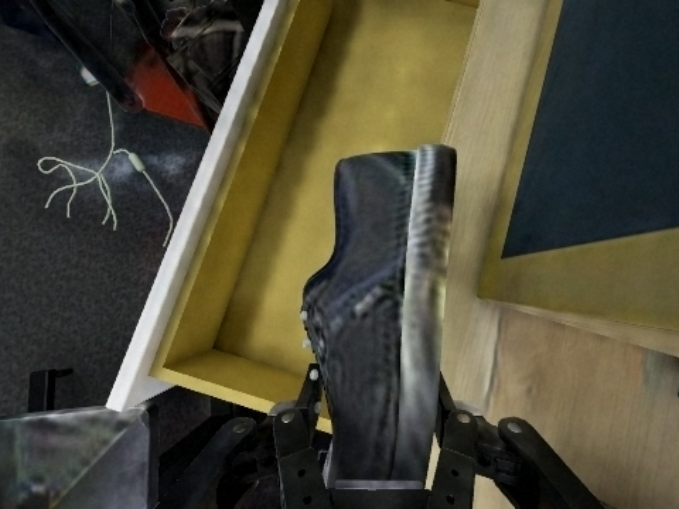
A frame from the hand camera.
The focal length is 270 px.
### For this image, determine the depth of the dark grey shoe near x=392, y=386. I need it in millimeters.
Maybe 112 mm.

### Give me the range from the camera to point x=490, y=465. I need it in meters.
Depth: 0.102 m.

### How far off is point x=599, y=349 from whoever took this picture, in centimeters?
Somewhere near 21.9 cm.

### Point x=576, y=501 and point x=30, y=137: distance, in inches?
79.0 in or so.

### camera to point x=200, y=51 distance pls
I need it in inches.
I'd estimate 39.2 in.

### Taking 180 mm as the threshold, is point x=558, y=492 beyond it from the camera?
no

